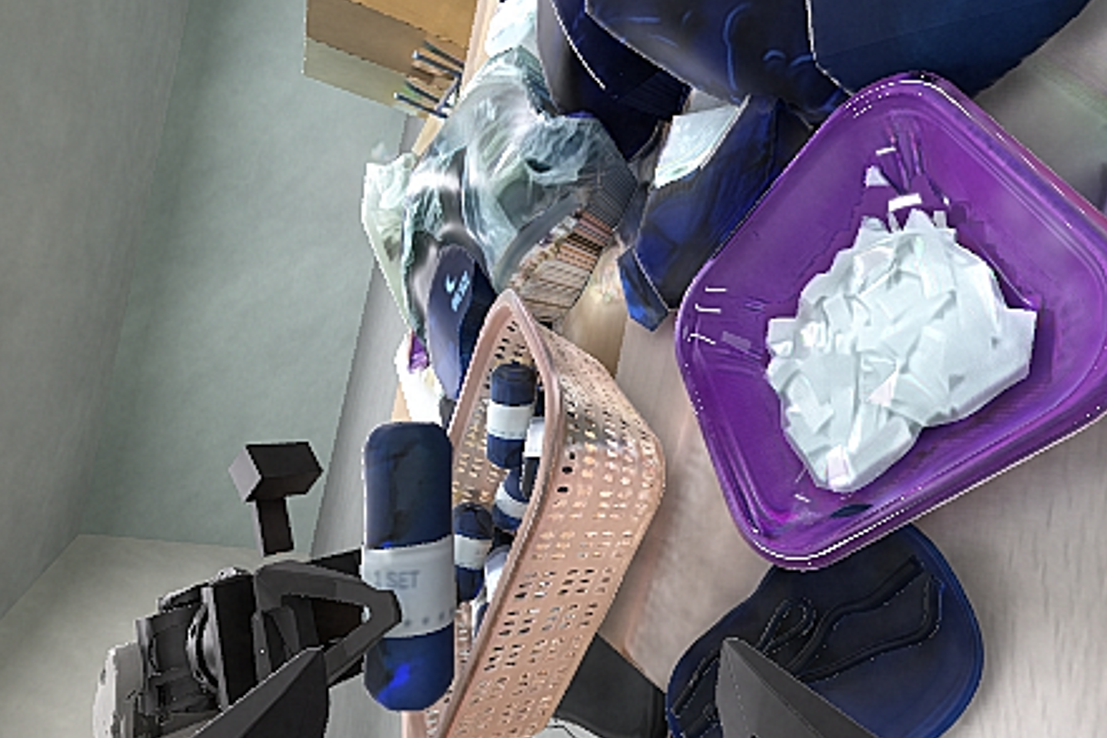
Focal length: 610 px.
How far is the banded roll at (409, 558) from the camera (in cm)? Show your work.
Actual size ≈ 13.2 cm
Edge pixels: (409, 421), (409, 712)
Size in pixels = 712 − 421 = 291 px
Depth = focal length × actual size / size in pixels = 610 × 13.2 / 291 = 27.7 cm
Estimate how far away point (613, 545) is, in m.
0.42
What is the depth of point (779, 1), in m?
0.31
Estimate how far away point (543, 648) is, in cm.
44.2
